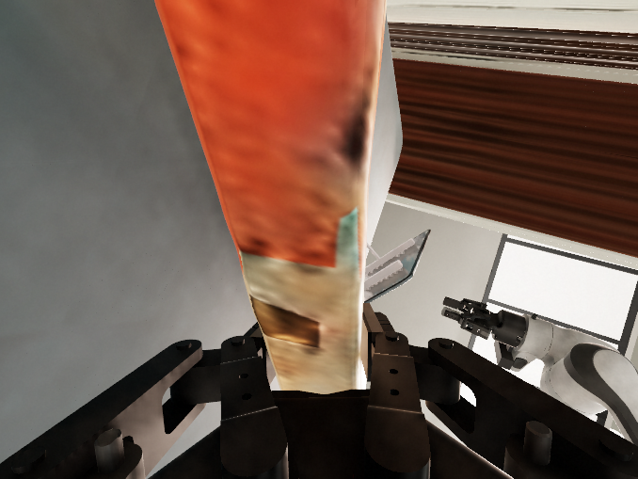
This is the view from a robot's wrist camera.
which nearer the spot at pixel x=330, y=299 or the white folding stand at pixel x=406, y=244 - The spot at pixel x=330, y=299
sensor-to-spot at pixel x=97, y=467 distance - 7 centimetres
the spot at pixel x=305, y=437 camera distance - 7 centimetres
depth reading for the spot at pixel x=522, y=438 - 7 centimetres
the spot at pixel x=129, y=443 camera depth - 7 centimetres
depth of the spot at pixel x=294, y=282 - 9 centimetres
